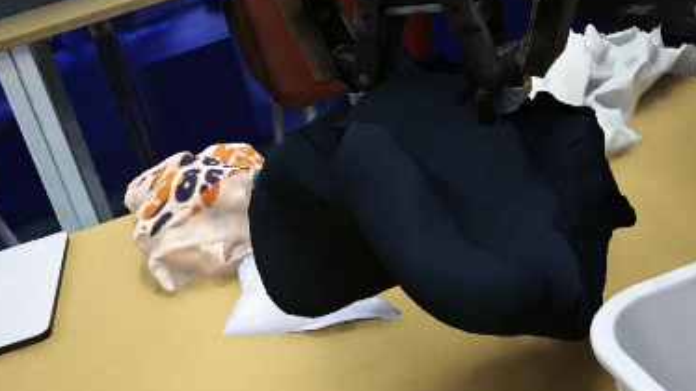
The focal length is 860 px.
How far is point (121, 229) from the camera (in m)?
0.828
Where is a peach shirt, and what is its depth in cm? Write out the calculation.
Location: (192, 198)
Edge pixels: (187, 152), (215, 279)
Apparent span = √((215 - 187)² + (279 - 152)²) = 130 px
Actual span ≈ 10.6 cm
Depth = focal length × actual span / apparent span = 860 × 10.6 / 130 = 70.1 cm
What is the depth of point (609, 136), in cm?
69.3
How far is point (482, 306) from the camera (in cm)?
29.8
